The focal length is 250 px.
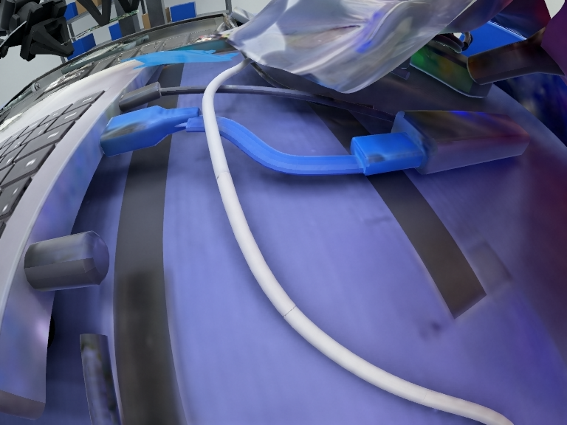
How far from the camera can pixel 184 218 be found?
0.071 meters

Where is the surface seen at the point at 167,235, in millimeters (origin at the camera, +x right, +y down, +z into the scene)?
(-33, 7, 67)

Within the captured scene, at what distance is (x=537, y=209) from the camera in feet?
0.238

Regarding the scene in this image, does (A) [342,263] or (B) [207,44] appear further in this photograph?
(B) [207,44]

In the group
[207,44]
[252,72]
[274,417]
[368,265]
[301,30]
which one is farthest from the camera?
[207,44]

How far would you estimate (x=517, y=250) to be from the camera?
0.200 ft

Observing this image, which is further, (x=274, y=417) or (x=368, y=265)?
(x=368, y=265)

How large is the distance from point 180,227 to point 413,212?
0.071 metres

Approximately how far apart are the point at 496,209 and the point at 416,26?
0.086 meters

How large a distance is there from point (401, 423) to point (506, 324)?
1.68 inches

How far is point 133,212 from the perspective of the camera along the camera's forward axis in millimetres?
72

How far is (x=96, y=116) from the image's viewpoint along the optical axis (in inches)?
2.68

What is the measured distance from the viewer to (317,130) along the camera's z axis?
0.099m

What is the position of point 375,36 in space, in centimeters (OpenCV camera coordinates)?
(4.4, -8.3, 9.2)

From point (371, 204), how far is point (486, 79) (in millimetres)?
154

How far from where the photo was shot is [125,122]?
0.070m

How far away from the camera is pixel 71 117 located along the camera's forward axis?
0.074 metres
